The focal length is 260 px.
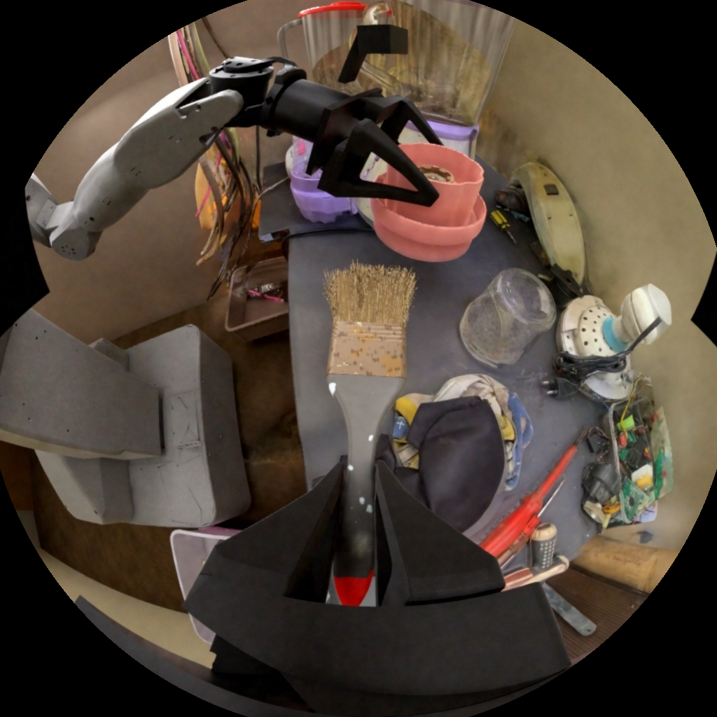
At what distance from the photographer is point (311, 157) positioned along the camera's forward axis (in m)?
0.155

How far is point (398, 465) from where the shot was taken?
0.227 m

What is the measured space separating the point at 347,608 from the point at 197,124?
0.310 m

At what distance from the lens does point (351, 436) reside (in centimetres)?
11.2

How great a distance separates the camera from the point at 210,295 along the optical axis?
0.581 meters

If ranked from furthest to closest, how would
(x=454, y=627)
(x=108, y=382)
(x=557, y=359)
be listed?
(x=108, y=382) > (x=557, y=359) > (x=454, y=627)

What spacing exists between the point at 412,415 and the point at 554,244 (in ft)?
1.259

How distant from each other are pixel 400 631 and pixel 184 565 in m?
0.660

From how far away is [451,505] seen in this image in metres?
0.172

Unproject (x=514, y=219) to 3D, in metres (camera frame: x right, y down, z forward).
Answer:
(0.298, -0.265, 0.380)

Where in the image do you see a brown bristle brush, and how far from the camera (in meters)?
[362, 303], 0.144 meters

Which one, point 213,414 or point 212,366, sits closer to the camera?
point 213,414

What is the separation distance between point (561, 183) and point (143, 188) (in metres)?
0.657

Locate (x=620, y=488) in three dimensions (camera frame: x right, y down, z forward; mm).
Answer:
(332, 165, 174)

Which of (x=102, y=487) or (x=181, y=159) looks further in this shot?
(x=102, y=487)

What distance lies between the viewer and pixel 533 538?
0.618 feet

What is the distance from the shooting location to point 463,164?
0.591 ft

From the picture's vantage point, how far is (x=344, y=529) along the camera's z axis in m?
0.092
